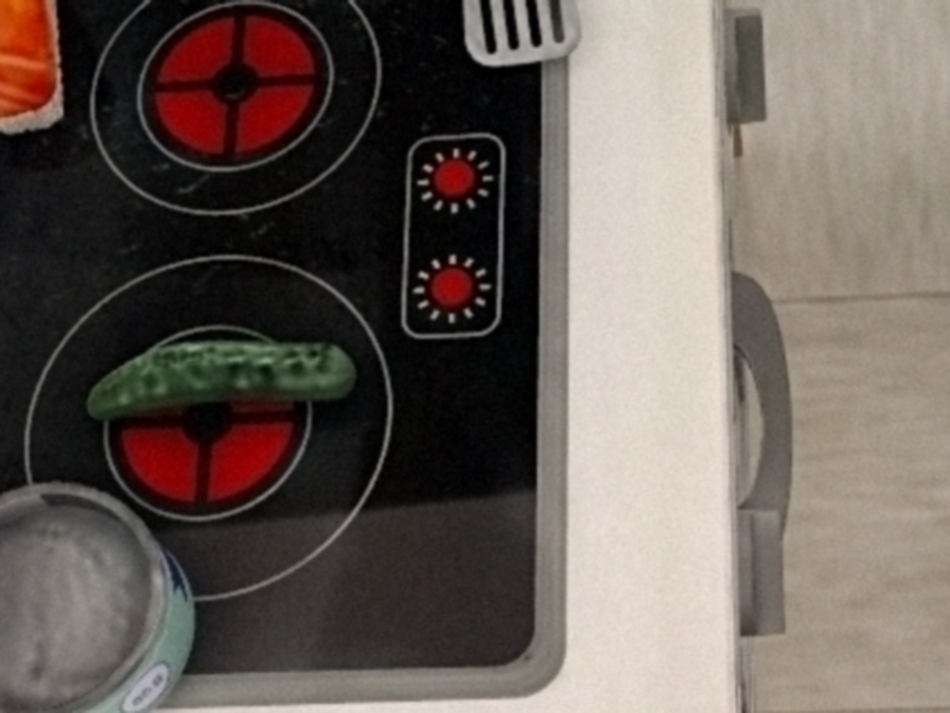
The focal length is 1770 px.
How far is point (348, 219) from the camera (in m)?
0.53
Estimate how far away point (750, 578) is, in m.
0.53
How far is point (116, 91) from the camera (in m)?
0.55
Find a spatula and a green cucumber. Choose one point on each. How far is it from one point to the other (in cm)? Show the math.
Spatula: pixel (472, 30), depth: about 54.4 cm
Green cucumber: pixel (181, 380), depth: about 49.8 cm
Difference in the image plane: about 13.5 cm
Depth difference = 54.4 - 49.8 = 4.6 cm
Total distance = sqrt(difference in the image plane^2 + depth difference^2) = sqrt(13.5^2 + 4.6^2) = 14.3 cm
